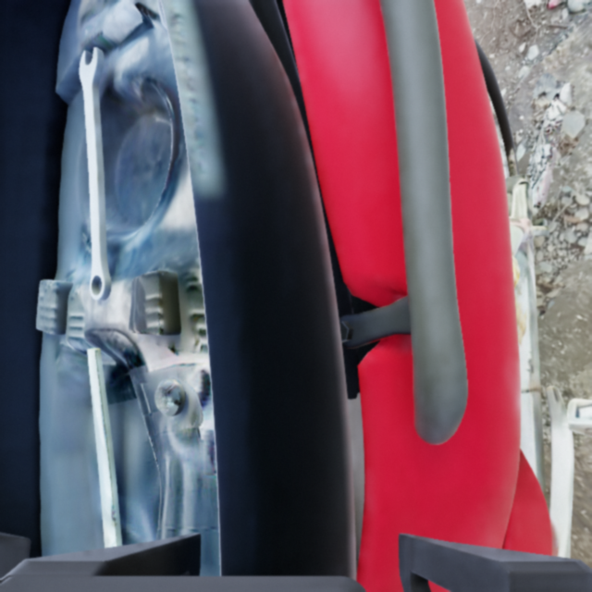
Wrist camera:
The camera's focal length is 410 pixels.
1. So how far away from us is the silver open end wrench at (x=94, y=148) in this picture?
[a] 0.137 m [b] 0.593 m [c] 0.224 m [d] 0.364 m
c
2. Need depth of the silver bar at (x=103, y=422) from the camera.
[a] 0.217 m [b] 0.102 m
a
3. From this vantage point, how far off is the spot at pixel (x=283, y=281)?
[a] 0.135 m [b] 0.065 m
a
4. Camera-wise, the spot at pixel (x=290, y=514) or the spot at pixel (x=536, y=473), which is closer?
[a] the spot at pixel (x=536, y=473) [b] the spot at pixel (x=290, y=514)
b
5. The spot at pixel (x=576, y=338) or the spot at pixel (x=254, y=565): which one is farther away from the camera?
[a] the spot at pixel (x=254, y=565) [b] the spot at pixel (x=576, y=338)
b
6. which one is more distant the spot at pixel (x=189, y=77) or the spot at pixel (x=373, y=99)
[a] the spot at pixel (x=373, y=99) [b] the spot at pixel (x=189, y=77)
a
